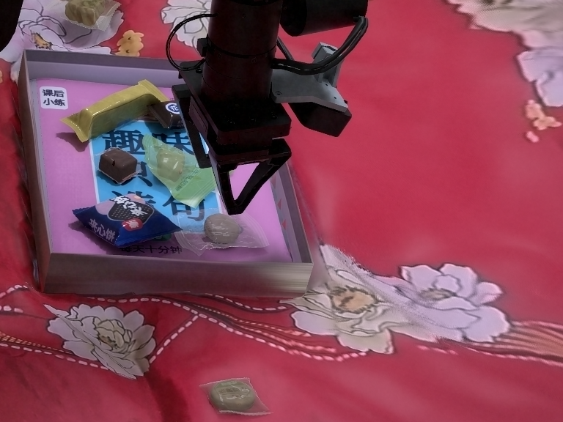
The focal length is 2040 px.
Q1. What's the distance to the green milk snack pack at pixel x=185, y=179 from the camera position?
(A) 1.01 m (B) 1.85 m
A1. B

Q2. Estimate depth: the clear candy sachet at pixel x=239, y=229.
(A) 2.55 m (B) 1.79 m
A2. B

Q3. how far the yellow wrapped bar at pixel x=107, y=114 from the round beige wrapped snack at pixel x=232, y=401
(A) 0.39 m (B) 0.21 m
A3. A

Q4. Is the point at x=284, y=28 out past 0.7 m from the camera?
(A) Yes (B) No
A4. A

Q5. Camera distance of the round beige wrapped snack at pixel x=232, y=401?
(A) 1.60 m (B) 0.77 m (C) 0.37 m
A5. A

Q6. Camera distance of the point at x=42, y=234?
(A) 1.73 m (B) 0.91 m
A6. A

